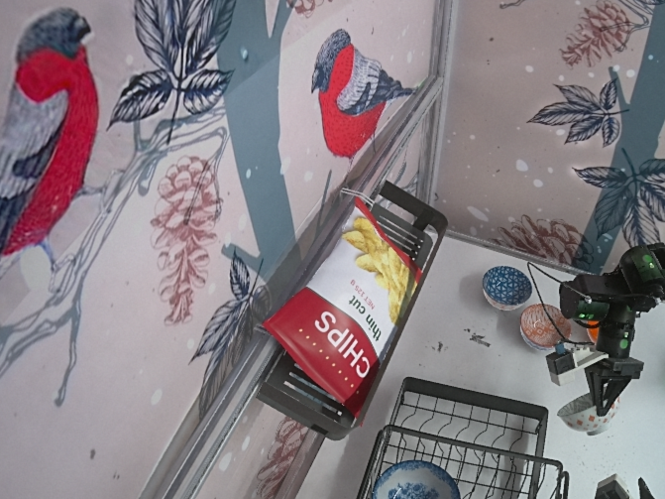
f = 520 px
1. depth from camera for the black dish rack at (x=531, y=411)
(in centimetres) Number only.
90.3
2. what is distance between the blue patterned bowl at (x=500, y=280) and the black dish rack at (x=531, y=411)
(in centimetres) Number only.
35.7
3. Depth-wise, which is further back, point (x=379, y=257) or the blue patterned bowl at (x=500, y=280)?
blue patterned bowl at (x=500, y=280)
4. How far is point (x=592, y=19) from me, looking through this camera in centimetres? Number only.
83.9
